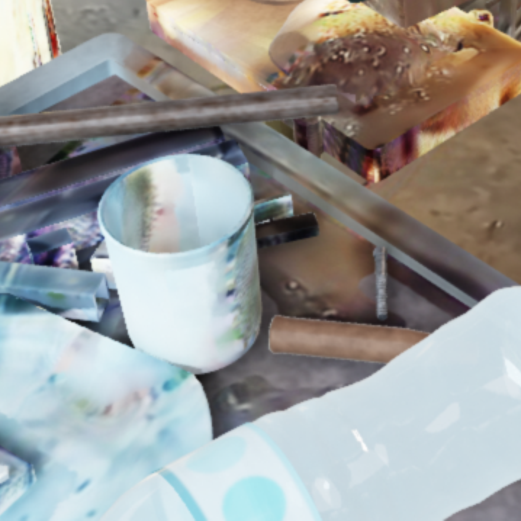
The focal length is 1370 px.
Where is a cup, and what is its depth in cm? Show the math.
Pixel: (183, 306)
Endpoints: (163, 157), (216, 370)
Apparent size = sqrt((216 - 163)^2 + (370 - 157)^2) = 219 px
Actual size: about 10.5 cm
Depth = focal length * actual size / apparent size = 1370 * 10.5 / 219 = 65.7 cm
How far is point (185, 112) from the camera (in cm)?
76.3
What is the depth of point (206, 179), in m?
0.666
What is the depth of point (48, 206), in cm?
72.7
